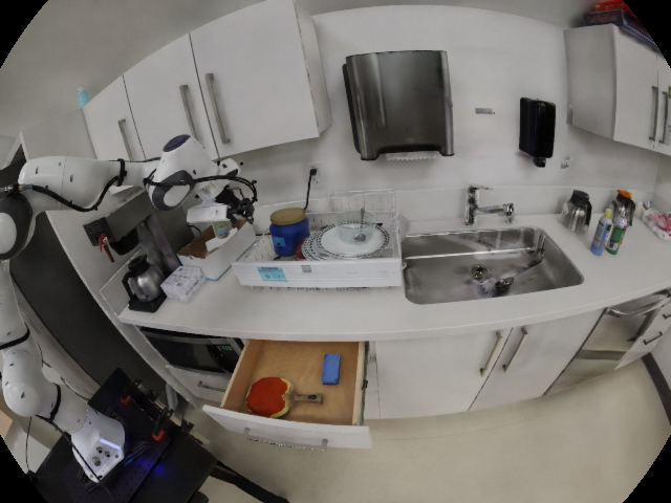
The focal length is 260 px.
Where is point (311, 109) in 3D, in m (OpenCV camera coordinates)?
(-0.067, -0.402, 0.669)

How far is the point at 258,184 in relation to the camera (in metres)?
1.17

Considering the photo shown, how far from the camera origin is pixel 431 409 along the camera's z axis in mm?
1030

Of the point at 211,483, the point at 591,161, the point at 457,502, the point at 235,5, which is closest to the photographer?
the point at 235,5

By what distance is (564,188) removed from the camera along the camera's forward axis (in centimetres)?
93.6

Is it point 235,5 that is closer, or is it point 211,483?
point 235,5

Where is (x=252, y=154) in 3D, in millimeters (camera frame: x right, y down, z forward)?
(-374, -435, 1086)

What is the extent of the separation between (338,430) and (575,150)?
150.3 centimetres

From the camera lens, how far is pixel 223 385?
111.4 cm

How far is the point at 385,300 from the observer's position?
78.8 cm

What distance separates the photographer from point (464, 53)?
735mm

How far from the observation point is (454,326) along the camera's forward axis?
0.65 m

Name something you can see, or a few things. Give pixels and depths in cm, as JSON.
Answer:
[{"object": "red table tennis paddle", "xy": [268, 390], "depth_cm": 73.5}, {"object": "silver coffee pot", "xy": [579, 216], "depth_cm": 81.5}, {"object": "cabinet door", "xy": [241, 103], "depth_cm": 66.8}, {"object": "dishwasher door", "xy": [614, 322], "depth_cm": 60.5}, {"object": "open wooden drawer", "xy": [265, 359], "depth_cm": 85.4}]

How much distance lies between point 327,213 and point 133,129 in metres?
0.91

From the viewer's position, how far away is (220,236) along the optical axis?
1.13 metres

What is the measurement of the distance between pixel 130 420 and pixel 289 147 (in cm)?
118.5

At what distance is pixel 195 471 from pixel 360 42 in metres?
1.45

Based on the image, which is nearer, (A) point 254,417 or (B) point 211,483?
(A) point 254,417
